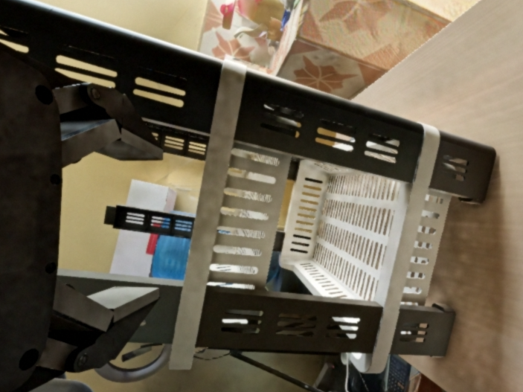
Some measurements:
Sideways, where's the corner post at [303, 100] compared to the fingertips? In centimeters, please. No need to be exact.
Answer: right: 10 cm
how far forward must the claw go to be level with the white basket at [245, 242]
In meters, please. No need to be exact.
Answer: roughly 0.10 m
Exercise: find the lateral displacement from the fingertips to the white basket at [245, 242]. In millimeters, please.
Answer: right: 41 mm
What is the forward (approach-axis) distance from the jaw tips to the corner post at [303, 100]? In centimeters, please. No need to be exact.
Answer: roughly 7 cm
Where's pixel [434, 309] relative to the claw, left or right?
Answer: right
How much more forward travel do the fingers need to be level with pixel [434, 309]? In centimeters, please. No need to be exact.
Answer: roughly 16 cm
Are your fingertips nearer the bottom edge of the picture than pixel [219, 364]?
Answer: no
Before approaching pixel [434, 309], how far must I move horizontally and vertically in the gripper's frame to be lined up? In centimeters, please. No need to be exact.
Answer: right: 25 cm, then down: 10 cm
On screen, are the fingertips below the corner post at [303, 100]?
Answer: yes
